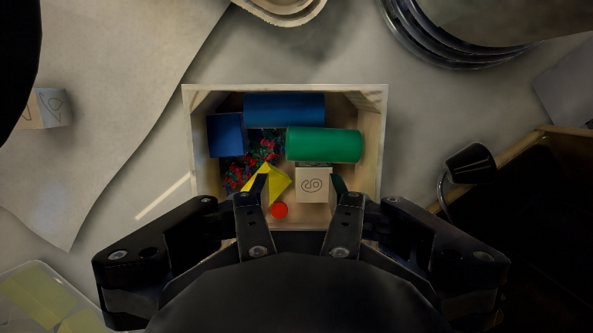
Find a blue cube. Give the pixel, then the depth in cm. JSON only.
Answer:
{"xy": [228, 125], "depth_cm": 20.7}

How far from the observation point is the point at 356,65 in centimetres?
22.9

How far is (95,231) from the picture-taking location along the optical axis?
262 millimetres

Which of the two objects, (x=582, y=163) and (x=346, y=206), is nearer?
(x=346, y=206)

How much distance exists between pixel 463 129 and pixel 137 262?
0.262 m

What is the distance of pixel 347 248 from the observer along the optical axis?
87 millimetres

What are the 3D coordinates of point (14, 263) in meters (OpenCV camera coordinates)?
(-0.276, 0.095, 0.269)

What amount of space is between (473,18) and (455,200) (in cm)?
15.1

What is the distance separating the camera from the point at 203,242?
139mm

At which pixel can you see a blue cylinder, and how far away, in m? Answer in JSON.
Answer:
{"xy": [264, 116], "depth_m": 0.203}

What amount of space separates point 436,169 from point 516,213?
0.223ft

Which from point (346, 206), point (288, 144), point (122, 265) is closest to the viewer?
point (122, 265)

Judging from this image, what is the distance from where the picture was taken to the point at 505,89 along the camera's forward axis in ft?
0.776

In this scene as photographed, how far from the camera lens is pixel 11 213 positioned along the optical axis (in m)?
0.255

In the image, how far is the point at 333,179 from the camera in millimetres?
170

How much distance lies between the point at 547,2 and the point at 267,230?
15.1cm

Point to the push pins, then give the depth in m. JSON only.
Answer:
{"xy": [269, 141], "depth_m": 0.232}

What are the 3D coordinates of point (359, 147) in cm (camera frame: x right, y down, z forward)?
(4.8, -1.4, 20.8)

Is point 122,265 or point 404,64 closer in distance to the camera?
point 122,265

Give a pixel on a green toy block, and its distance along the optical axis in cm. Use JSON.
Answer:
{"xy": [340, 148], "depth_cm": 20.6}

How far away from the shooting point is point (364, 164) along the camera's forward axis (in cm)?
21.6
